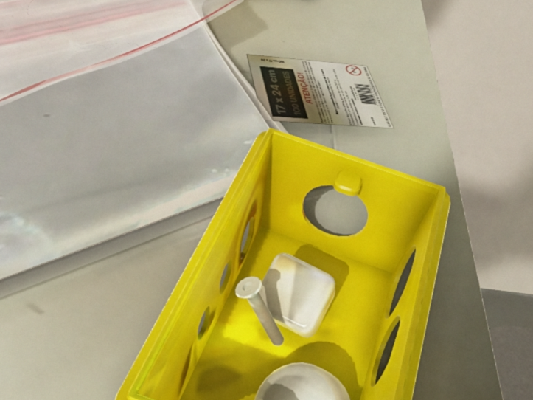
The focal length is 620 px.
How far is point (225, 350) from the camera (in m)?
0.187
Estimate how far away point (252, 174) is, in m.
0.179
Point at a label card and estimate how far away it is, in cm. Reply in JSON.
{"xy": [325, 91], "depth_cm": 26.8}
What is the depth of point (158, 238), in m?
0.213
